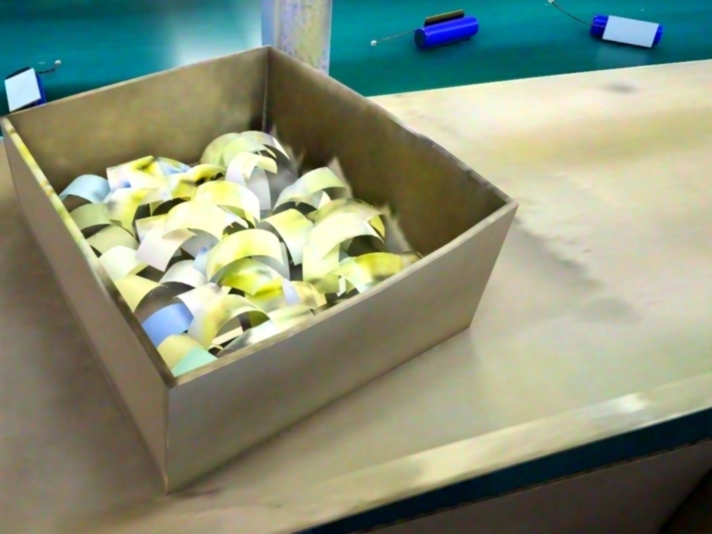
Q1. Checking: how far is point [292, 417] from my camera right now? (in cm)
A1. 26.8 cm

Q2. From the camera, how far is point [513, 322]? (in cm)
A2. 33.0 cm

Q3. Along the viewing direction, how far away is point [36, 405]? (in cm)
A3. 27.4 cm

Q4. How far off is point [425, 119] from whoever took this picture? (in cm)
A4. 47.9 cm

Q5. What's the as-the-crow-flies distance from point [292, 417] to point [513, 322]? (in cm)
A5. 13.1 cm

